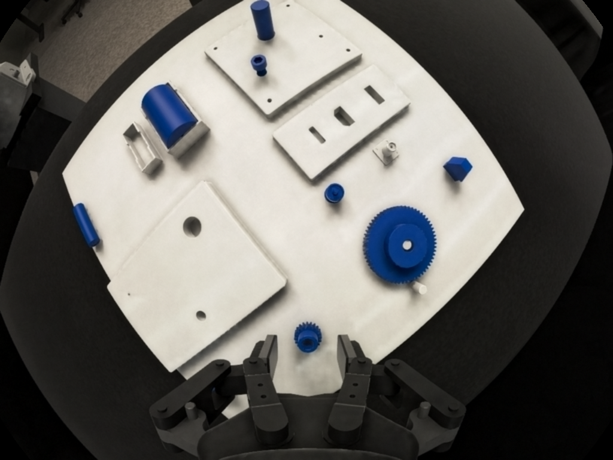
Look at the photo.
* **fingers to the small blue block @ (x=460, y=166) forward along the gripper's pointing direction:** 8 millimeters.
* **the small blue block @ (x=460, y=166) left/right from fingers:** Right: 124 millimeters.
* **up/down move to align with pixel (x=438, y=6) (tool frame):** In the gripper frame, the vertical correction needed to align with pixel (x=438, y=6) is 378 millimeters up.
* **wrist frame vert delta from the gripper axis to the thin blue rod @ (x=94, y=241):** Up: 74 millimeters.
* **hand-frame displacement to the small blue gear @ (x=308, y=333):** Right: 1 millimeter, then up: 6 millimeters, then forward: 15 millimeters.
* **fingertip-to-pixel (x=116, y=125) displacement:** Left: 205 millimeters, then up: 198 millimeters, then forward: 34 millimeters.
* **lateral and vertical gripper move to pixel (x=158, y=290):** Left: 128 millimeters, then up: 33 millimeters.
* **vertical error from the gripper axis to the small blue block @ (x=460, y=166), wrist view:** Up: 137 millimeters.
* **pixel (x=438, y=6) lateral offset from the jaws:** Right: 173 millimeters.
